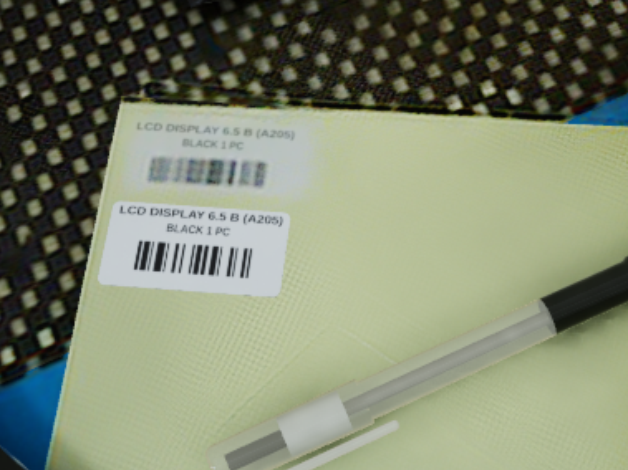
> Estimate the distance between the camera and pixel <623, 290>.
A: 37.3cm
B: 22.1cm
B
> How far from the pen seen at <327, 416> is the white barcode label seen at <246, 239>?
A: 2.4cm
B: 4.3cm
C: 1.4cm
B
> From where this photo was taken, how far away is the pen seen at <327, 416>?
A: 38.8cm
B: 21.7cm
B
> Could you estimate how far the white barcode label seen at <246, 239> is from the camera?
A: 46.9cm
B: 12.3cm
C: 24.0cm
D: 91.5cm
C
> Distance from pixel <532, 55> to pixel <280, 115>?
A: 3.1cm
B: 1.7cm
C: 5.7cm
D: 0.9cm
C
